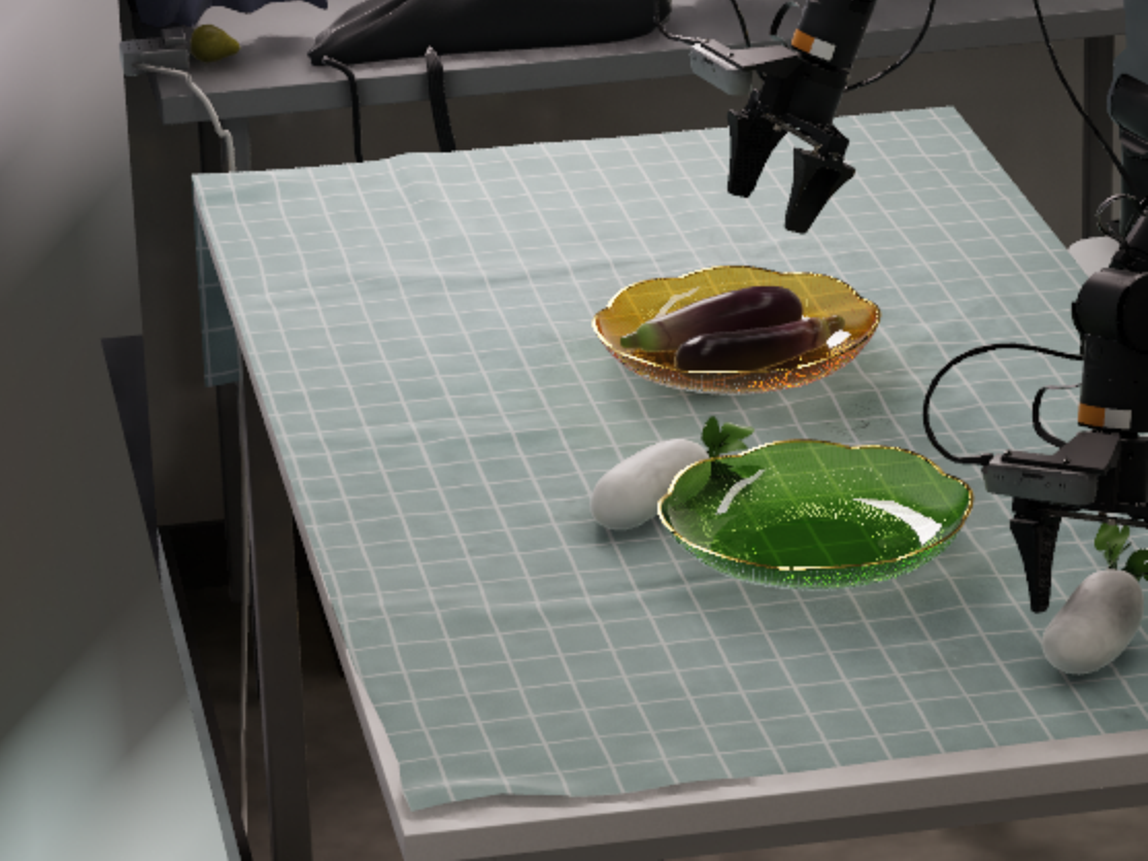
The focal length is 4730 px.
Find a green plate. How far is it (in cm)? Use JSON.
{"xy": [796, 540], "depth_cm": 377.6}
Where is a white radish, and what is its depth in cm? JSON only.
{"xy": [1101, 633], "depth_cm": 351.9}
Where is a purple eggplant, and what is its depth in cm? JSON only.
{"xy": [697, 349], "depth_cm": 405.3}
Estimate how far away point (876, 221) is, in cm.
443.2
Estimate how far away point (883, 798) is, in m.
3.403
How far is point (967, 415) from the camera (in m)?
4.000
